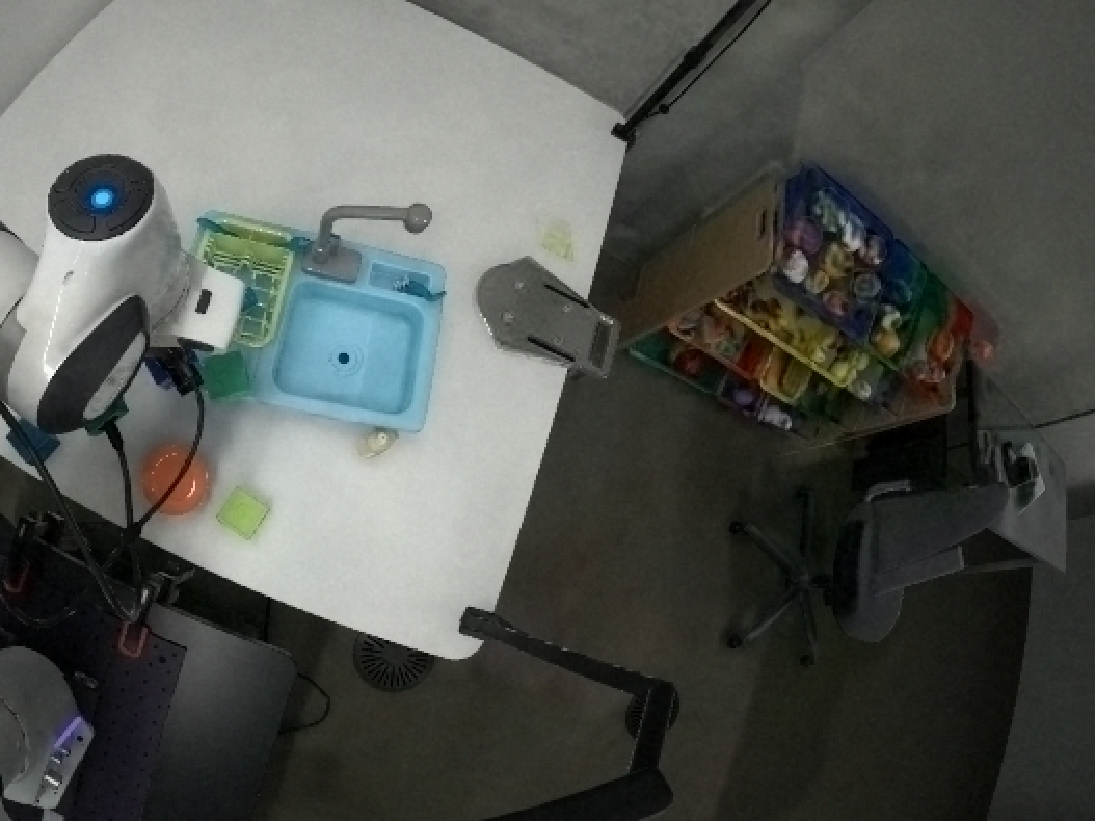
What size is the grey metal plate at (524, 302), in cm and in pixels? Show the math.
Physical size ≈ 28.9 cm
Edges: (478, 279), (607, 375)
Apparent size = √((607 - 478)² + (375 - 279)²) = 161 px
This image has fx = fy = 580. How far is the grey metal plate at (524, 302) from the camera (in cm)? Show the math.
Distance = focal length · physical size / apparent size = 580 · 28.9 / 161 = 104.1 cm
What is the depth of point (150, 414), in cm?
74.8
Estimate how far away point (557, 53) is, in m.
1.20
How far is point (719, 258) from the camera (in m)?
1.33
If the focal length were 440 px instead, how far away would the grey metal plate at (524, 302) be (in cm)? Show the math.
Distance = focal length · physical size / apparent size = 440 · 28.9 / 161 = 79.0 cm
